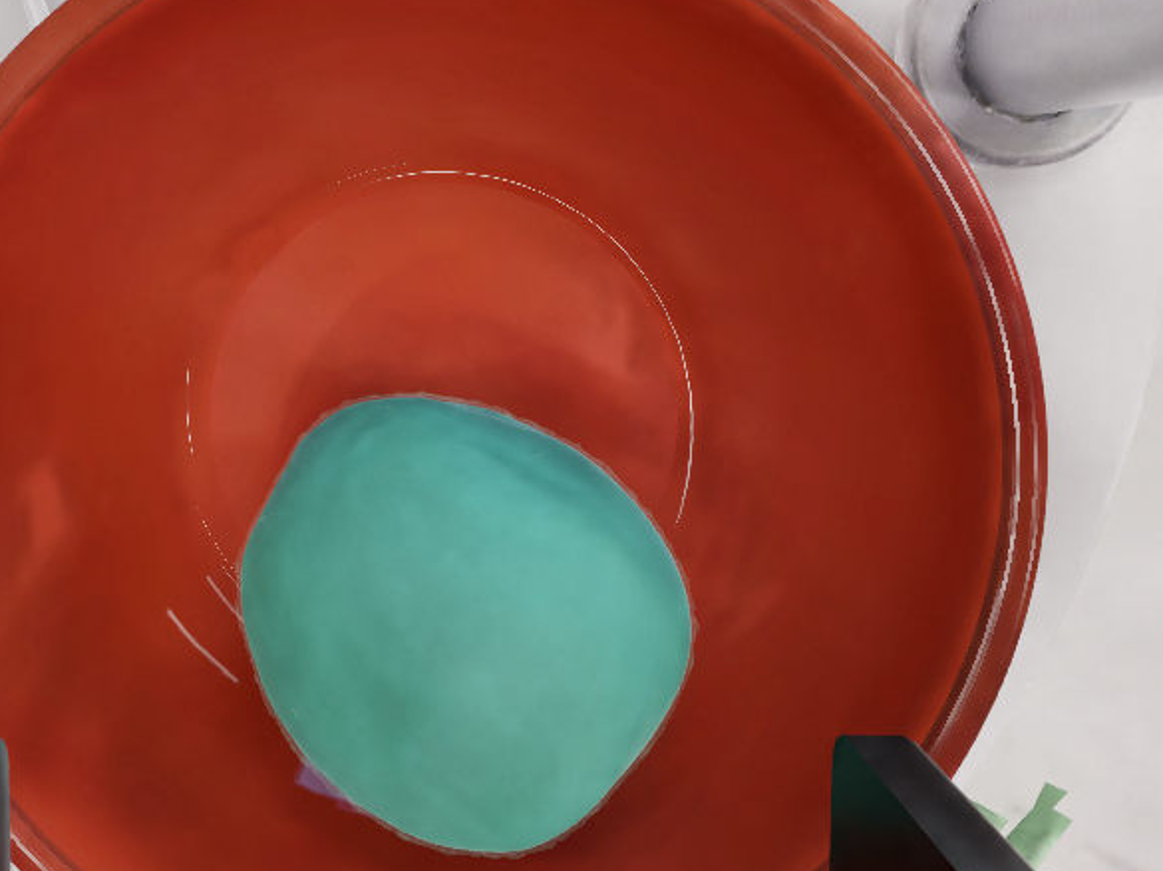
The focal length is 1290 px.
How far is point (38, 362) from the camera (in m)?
0.198
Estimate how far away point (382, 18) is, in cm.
19.2
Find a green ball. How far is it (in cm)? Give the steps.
Location: (476, 671)
Edges: (262, 504), (657, 741)
Apparent size = sqrt((657 - 262)^2 + (741 - 504)^2) = 461 px
Physical size ≈ 6.3 cm
Depth = focal length * physical size / apparent size = 1290 * 6.3 / 461 = 17.6 cm
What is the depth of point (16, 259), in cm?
18.7
